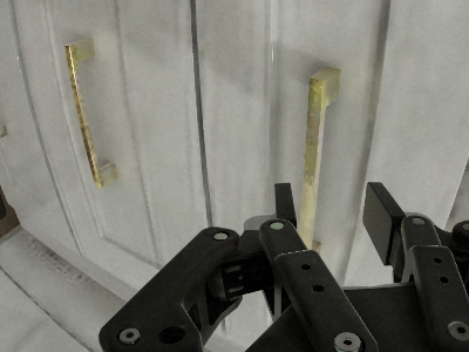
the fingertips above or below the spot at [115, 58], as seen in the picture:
below
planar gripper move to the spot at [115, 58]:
15.3 cm left / 6.1 cm up
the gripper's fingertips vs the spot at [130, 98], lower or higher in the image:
lower
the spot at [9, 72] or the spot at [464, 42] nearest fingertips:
the spot at [464, 42]
